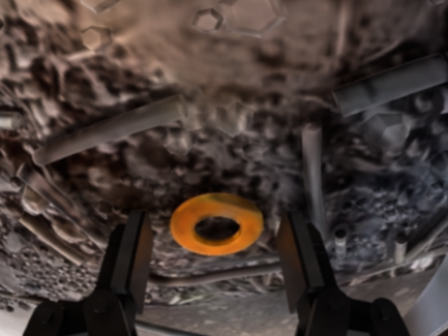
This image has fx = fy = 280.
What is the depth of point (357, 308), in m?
0.079
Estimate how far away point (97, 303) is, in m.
0.075
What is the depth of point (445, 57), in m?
0.048
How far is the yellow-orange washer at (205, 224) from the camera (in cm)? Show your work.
True size ≈ 4.0 cm
Endpoints: (169, 224), (263, 224)
Size in the image = 263 - 169 = 94 px
Depth = focal length * true size / size in the image = 280 * 4.0 / 94 = 11.9 cm
